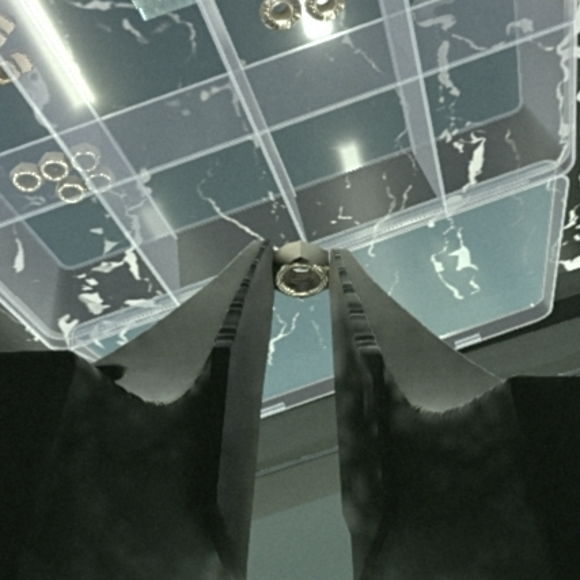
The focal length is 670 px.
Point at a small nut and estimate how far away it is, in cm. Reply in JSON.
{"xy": [284, 256], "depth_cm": 14.4}
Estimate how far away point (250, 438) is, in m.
0.115
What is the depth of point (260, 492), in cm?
42.9
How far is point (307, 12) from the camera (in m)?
0.211
